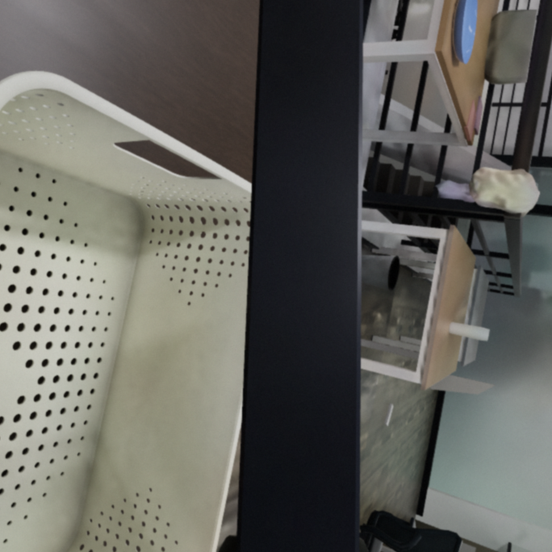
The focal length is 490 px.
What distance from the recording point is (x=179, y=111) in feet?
1.608

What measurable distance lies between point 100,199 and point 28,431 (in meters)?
0.199

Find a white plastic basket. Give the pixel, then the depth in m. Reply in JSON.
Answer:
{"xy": [192, 356], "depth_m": 0.422}

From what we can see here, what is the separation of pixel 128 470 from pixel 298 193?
434mm

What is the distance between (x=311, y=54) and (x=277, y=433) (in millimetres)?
53

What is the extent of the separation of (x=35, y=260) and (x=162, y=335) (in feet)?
0.409

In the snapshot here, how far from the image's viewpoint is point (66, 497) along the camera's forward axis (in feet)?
1.435

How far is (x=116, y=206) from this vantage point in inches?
16.95

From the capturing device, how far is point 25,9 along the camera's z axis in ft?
1.101

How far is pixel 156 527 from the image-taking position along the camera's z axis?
0.418 meters

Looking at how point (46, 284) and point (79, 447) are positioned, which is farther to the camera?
point (79, 447)

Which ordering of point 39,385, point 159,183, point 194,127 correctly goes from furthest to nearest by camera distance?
point 194,127
point 39,385
point 159,183

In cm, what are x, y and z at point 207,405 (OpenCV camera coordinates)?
(-5.8, 10.9, 41.1)

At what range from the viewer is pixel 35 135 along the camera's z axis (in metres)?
0.283

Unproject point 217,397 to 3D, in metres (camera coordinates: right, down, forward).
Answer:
(-0.049, 0.101, 0.407)

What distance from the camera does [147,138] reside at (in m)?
0.262

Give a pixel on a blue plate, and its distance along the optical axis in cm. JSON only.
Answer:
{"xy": [459, 36], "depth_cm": 161.2}

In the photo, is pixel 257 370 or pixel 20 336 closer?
pixel 257 370

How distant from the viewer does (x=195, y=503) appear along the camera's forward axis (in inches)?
15.95
